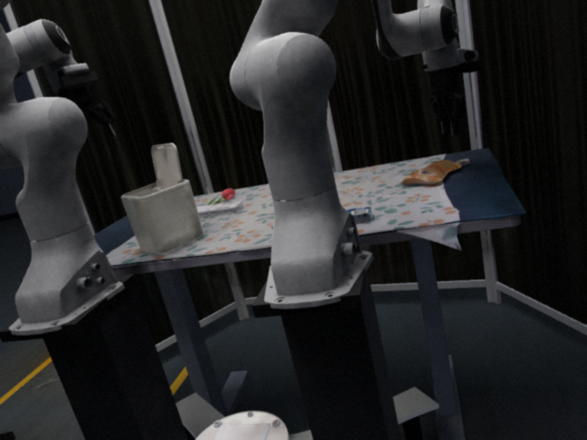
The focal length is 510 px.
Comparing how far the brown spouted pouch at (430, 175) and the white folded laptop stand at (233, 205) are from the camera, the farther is the white folded laptop stand.
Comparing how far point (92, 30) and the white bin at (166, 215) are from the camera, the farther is point (92, 30).
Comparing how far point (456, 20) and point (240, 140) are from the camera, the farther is point (240, 140).
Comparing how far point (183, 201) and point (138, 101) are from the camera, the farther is point (138, 101).
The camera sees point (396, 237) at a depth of 1.0 meters.
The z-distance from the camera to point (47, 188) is 0.9 meters.
